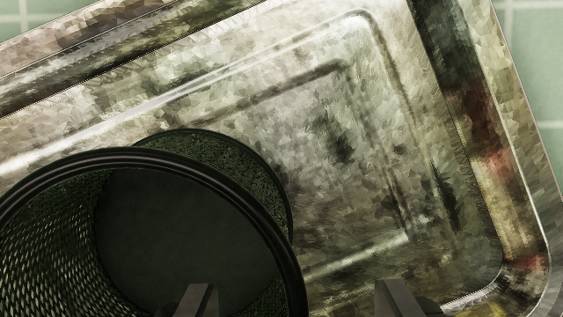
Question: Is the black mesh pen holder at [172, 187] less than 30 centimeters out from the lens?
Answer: yep

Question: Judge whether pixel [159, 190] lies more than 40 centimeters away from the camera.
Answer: nope

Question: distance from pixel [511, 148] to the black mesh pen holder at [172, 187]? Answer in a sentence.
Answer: The segment joining pixel [511, 148] and the black mesh pen holder at [172, 187] has a length of 13.3 centimeters.

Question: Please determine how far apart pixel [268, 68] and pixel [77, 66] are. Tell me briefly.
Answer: Straight-line distance, pixel [268, 68] to pixel [77, 66]: 7.4 centimeters.

